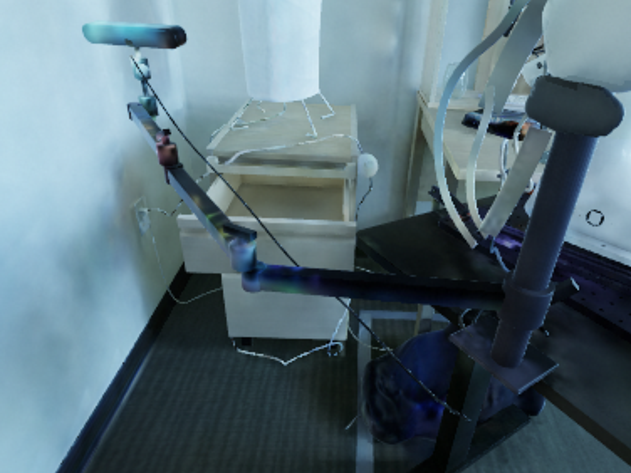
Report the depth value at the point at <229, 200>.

52in

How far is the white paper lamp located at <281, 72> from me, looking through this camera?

47in

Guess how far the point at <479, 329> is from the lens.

20in

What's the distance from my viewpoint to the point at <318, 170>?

47in

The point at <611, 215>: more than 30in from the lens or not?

no

